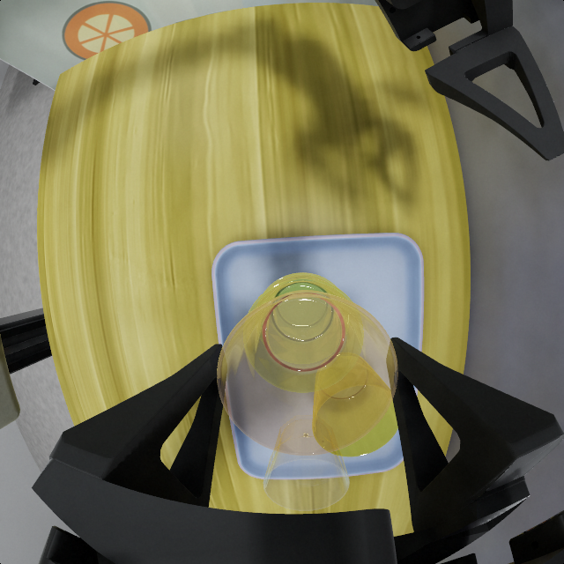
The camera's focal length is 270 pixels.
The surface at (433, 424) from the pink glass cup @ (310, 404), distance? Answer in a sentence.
The straight-line distance between the surface at (433, 424) and the pink glass cup @ (310, 404) is 26.6 centimetres.
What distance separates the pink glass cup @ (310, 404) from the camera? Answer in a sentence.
From the look of it, the pink glass cup @ (310, 404) is 13.8 centimetres from the camera.
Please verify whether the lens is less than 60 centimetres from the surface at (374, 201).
Yes.
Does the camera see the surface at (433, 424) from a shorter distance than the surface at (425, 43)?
No.
